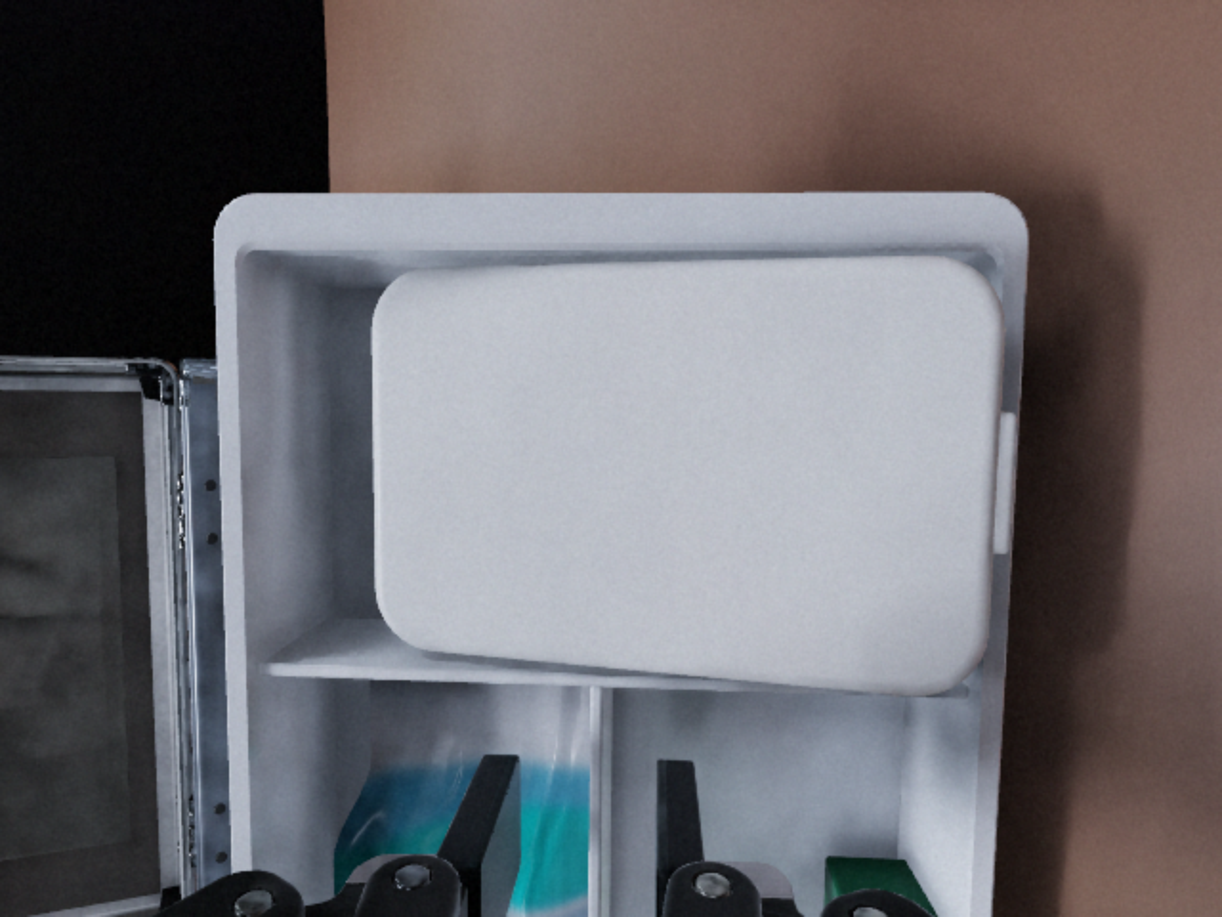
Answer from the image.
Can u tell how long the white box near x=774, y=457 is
112 mm.

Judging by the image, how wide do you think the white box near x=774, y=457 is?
72 mm.

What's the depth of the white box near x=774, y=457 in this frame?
142 mm.

